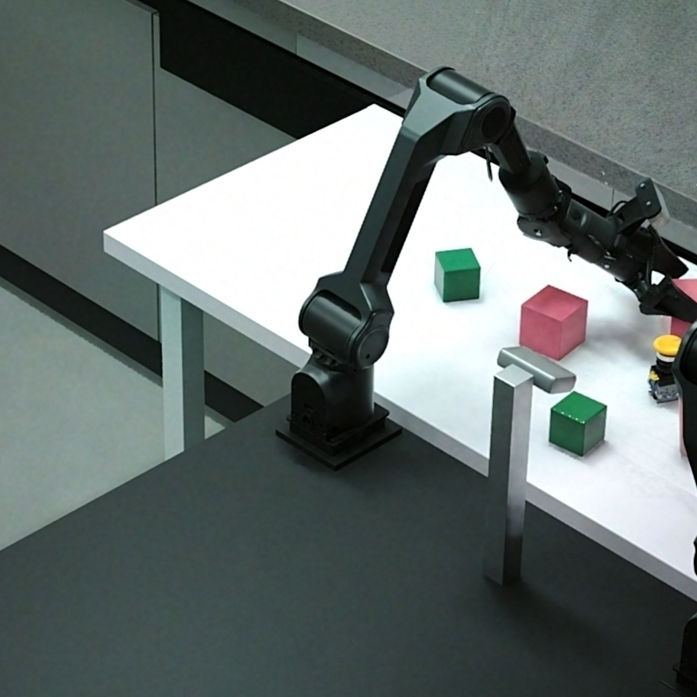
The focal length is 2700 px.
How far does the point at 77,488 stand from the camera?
168.45 inches

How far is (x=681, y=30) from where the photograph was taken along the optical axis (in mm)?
3797

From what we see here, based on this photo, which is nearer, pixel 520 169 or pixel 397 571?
pixel 397 571

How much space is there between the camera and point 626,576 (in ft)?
9.63

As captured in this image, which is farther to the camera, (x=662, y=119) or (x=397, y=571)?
(x=662, y=119)

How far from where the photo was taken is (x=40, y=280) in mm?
4698

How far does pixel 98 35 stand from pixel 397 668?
67.43 inches

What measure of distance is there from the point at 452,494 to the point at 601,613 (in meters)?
0.26

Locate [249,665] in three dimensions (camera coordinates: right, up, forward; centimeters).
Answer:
(-10.3, -32.9, 280.5)

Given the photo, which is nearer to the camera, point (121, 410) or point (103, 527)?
point (103, 527)

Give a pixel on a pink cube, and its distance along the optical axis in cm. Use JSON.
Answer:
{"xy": [548, 326], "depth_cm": 325.7}

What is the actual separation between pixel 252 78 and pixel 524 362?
130.4 centimetres

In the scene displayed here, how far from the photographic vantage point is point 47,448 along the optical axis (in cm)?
436.5

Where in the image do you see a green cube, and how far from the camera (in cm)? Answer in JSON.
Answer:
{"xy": [570, 433], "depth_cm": 310.4}

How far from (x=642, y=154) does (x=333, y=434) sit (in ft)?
2.21

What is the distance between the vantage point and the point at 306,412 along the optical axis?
10.131 ft

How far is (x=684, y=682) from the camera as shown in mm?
2782

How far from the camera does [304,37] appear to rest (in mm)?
3873

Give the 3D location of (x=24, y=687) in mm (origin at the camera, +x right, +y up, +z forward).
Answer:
(-332, -348, 2770)
